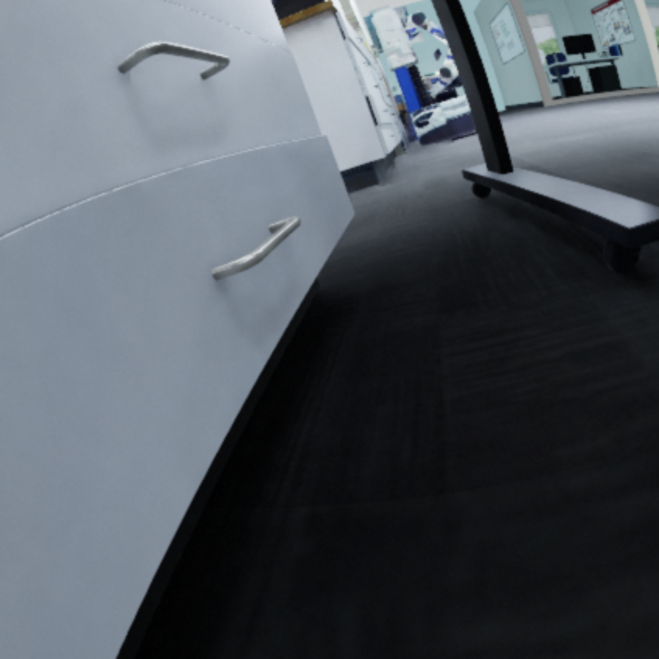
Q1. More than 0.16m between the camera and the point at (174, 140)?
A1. yes

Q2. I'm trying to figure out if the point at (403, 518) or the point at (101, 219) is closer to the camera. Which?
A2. the point at (101, 219)

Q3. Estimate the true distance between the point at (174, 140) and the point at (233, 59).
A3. about 0.171m

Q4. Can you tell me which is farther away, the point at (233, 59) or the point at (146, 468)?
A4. the point at (233, 59)

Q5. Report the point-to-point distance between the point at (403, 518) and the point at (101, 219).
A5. about 0.251m

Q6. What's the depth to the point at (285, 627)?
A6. about 0.198m

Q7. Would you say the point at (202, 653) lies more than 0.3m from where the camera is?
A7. no

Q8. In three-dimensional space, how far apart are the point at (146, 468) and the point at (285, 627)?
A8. about 0.145m

